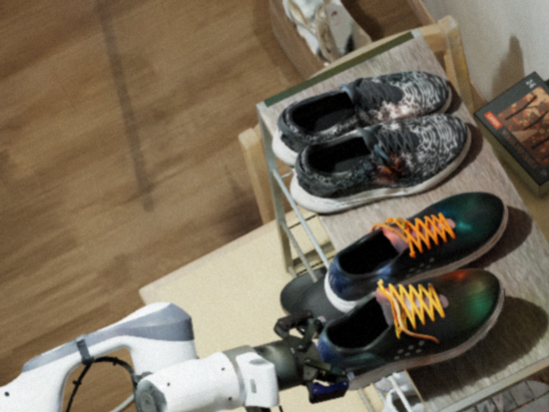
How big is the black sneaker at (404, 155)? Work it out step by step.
Real span: about 29.4 cm
Opposite edges: (290, 182), (470, 140)
Apparent span = sqrt((470 - 290)^2 + (182 - 140)^2) = 185 px
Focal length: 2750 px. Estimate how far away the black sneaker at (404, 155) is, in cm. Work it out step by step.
Distance = focal length * real span / apparent span = 2750 * 29.4 / 185 = 437.0 cm
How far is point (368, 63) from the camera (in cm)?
446.8
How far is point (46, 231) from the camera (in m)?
5.921
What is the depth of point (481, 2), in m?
5.549
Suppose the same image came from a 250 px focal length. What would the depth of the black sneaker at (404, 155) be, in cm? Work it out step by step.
Distance = focal length * real span / apparent span = 250 * 29.4 / 185 = 39.7 cm
